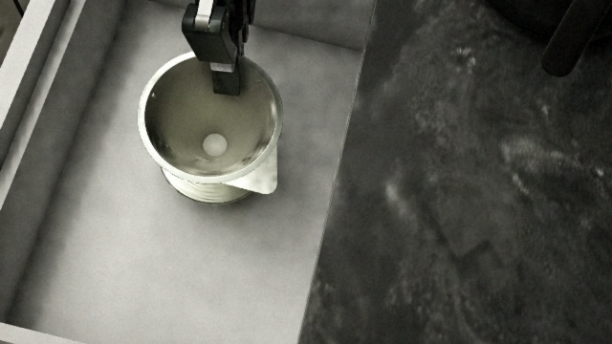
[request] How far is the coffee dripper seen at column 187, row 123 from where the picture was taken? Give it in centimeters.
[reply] 60.2 cm
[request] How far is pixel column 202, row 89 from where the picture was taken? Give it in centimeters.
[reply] 59.3 cm
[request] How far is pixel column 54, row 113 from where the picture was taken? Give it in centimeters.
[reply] 60.8 cm
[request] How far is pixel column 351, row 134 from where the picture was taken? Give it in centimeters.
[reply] 51.2 cm
